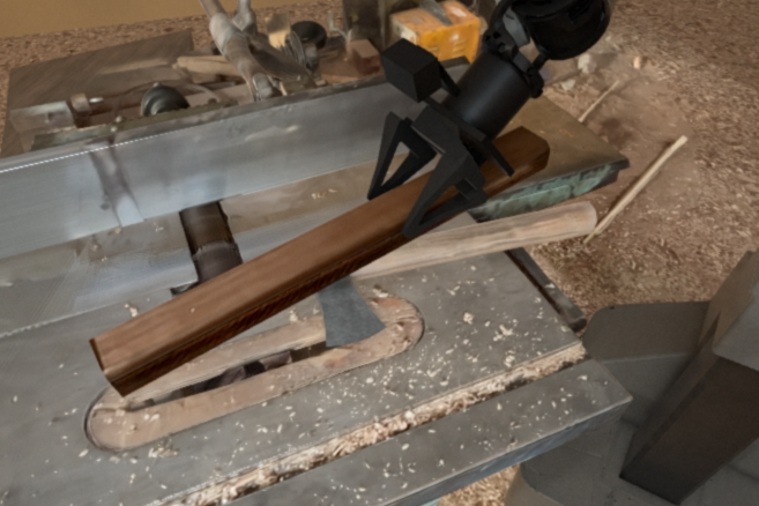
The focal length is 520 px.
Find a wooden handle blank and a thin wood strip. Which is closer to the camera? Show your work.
Wooden handle blank: at (352, 235), depth ≈ 45.7 cm
Thin wood strip: at (627, 194), depth ≈ 211.2 cm
Depths: 45.7 < 211.2
Closer: wooden handle blank
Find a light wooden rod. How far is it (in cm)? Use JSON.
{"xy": [443, 244], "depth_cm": 61.6}
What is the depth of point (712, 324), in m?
1.025
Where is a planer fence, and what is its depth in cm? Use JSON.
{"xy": [47, 180], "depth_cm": 61.1}
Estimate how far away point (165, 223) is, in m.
0.710
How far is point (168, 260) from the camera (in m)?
0.662
